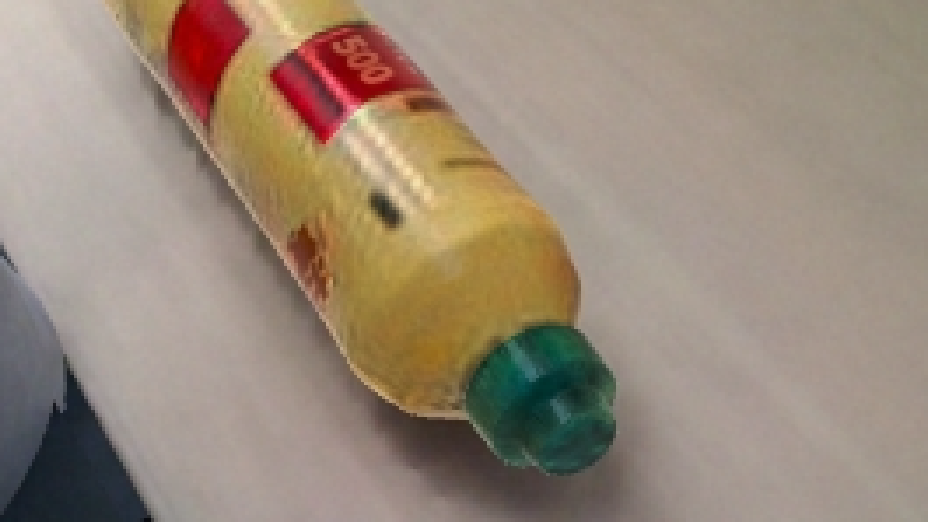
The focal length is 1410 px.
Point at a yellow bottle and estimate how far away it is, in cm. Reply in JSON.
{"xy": [393, 282], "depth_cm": 31.4}
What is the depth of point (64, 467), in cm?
33.7
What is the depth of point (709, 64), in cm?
42.9
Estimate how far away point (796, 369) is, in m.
0.350
